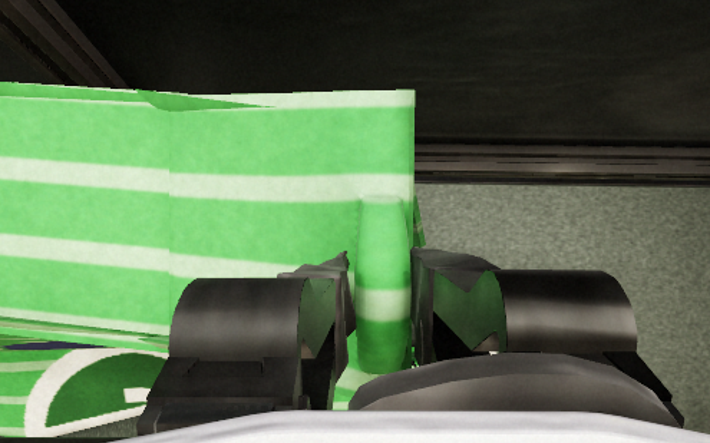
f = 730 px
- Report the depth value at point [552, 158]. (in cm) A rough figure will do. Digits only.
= 53
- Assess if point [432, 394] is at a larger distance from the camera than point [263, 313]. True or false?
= false
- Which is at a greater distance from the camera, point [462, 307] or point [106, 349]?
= point [106, 349]
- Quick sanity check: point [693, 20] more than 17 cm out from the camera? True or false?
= true
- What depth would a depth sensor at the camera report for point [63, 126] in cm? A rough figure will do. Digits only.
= 23
